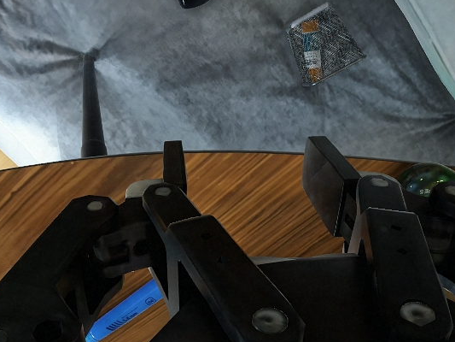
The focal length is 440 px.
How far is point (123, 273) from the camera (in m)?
0.123
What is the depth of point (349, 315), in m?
0.083
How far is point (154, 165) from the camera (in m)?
0.332
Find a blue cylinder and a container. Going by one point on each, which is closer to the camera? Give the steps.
Blue cylinder: pixel (128, 307), depth ≈ 37.3 cm
Container: pixel (292, 39), depth ≈ 73.4 cm
Compare the depths: 37.3 < 73.4
Closer: blue cylinder
